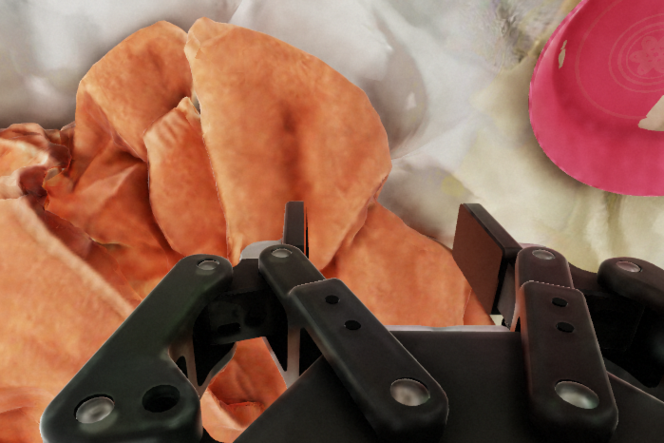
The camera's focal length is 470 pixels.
The horizontal offset in the image from the tool tip to the surface at (560,173) is 12.4 cm to the right.
The horizontal offset in the image from the tool tip to the surface at (442,108) is 5.3 cm to the right.
To point straight at the surface at (442,108), the robot's hand shifts in its camera picture up.
